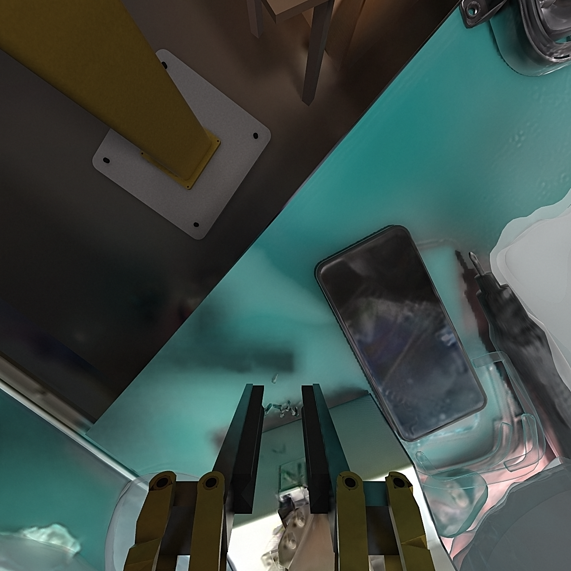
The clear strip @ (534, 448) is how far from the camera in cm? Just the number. 21.4
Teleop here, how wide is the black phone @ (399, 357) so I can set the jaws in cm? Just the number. 7.9
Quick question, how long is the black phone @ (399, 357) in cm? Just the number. 17.1
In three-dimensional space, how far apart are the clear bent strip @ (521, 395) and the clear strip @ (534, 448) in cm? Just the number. 5.0
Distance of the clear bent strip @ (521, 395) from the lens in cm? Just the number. 20.8
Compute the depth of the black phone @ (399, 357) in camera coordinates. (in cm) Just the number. 21.2
